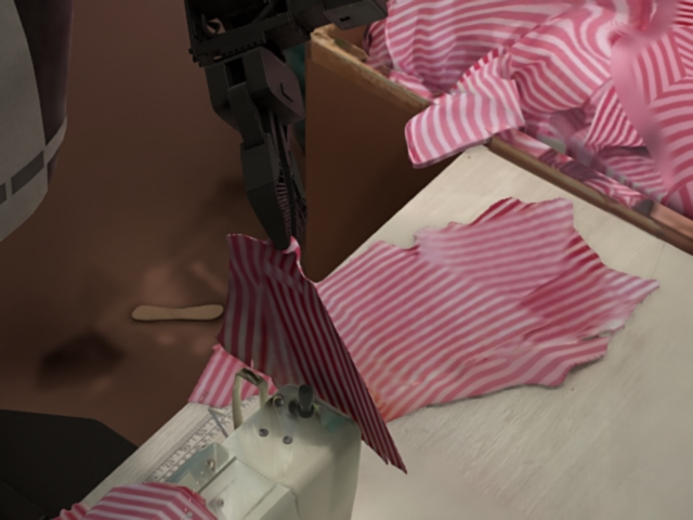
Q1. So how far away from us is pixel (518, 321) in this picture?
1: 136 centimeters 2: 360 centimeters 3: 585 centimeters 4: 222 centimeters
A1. 4

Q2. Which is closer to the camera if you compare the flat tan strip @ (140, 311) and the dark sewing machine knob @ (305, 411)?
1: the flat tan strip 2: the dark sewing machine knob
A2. 2

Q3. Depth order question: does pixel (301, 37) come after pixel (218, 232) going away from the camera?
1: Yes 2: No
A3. 2

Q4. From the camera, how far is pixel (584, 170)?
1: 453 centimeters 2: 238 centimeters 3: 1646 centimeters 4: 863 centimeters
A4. 2

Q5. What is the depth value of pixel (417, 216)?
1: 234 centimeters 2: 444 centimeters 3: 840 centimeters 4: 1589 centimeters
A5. 1

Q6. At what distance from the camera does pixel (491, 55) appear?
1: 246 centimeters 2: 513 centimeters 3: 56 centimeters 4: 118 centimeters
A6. 1

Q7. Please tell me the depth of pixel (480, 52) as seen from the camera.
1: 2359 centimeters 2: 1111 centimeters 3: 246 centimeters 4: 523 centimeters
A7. 3

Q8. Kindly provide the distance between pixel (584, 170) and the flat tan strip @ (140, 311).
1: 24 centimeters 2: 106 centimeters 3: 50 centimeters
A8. 2

